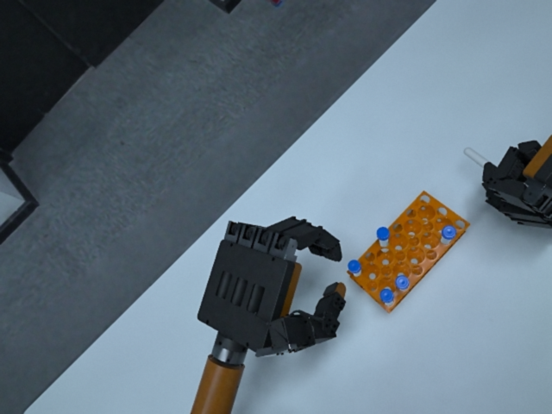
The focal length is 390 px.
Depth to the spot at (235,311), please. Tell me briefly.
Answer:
Roughly 0.51m.
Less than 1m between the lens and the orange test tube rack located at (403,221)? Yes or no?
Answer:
yes
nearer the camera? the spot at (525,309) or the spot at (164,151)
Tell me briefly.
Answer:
the spot at (525,309)
